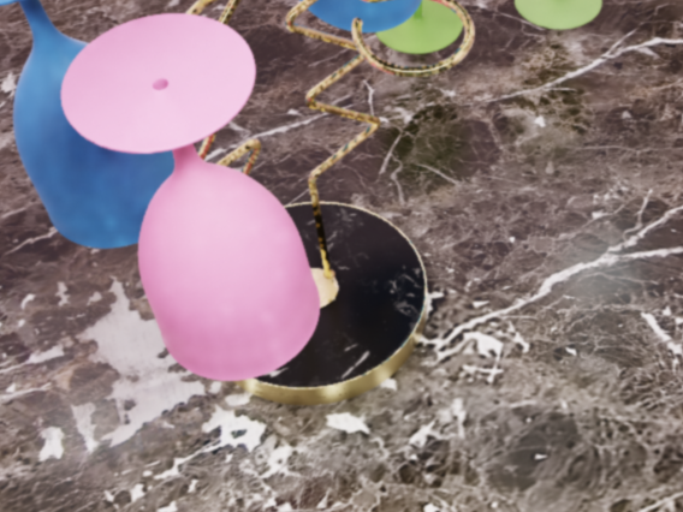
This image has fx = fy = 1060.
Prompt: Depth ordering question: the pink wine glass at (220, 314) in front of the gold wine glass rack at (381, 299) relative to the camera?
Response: Yes.

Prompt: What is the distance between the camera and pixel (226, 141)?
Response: Around 83.1 cm.

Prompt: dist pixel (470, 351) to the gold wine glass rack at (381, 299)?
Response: Around 6.8 cm.

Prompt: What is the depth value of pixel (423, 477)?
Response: Around 64.5 cm.

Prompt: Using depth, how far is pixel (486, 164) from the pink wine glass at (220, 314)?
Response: Around 35.9 cm.

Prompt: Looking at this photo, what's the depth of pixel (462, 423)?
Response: Around 66.5 cm.

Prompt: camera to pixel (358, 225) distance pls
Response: Around 74.4 cm.

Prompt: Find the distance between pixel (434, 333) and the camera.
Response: Around 70.7 cm.

